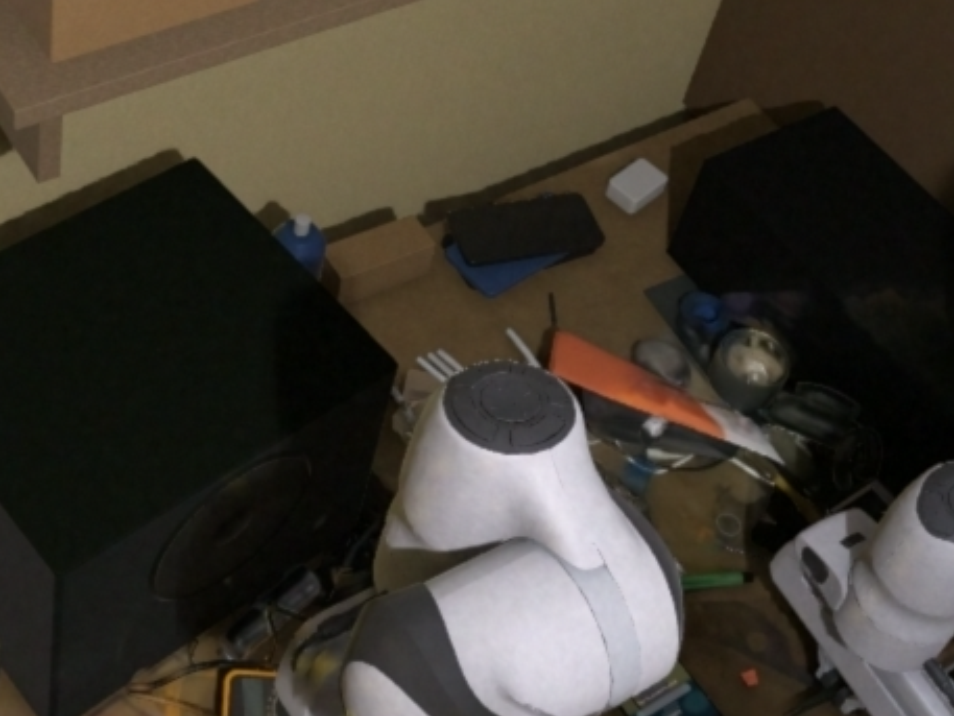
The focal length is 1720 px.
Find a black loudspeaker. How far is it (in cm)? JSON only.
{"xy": [115, 468], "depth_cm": 123.9}
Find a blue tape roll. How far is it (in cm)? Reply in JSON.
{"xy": [719, 312], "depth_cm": 172.6}
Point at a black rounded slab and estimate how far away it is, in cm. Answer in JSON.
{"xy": [510, 236], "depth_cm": 175.0}
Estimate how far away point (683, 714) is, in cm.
142.2
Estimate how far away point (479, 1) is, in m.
1.722
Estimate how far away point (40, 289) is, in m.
1.344
